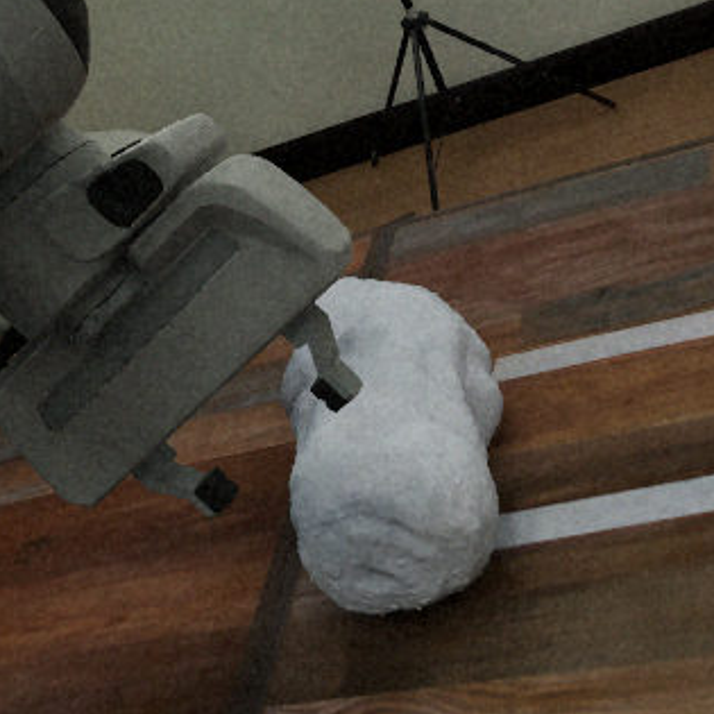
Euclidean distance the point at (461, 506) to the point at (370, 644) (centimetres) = 9.7
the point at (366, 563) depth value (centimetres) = 53.5
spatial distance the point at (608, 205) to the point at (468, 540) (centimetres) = 38.8
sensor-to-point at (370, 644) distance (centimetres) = 56.4
